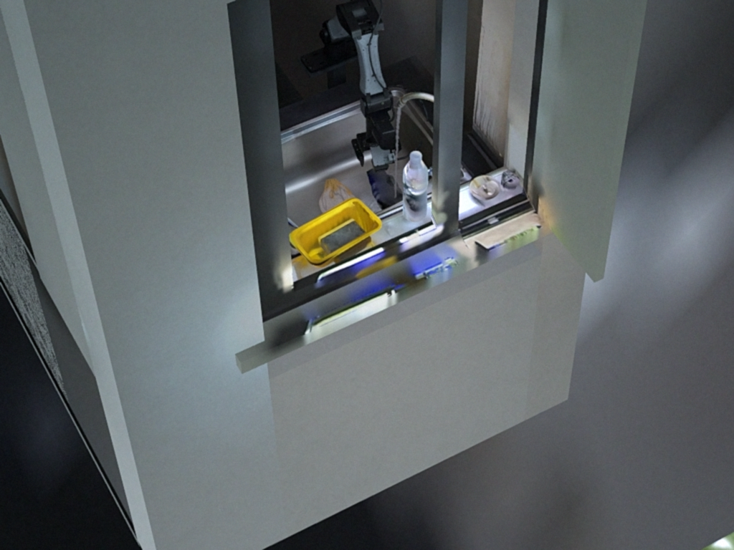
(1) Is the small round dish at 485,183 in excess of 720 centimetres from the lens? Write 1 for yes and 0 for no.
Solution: 0
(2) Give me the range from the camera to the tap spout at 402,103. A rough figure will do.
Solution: Maybe 436 centimetres.
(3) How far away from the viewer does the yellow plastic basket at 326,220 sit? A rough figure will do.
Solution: Roughly 421 centimetres.
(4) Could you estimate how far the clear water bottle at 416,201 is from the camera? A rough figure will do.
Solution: Somewhere near 420 centimetres.
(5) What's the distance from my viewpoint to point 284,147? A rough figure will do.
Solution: About 466 centimetres.
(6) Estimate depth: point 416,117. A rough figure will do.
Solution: The camera is 469 centimetres from point 416,117.
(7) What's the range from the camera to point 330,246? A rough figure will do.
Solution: It's roughly 418 centimetres from the lens.
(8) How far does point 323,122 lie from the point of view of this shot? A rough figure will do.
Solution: Roughly 469 centimetres.
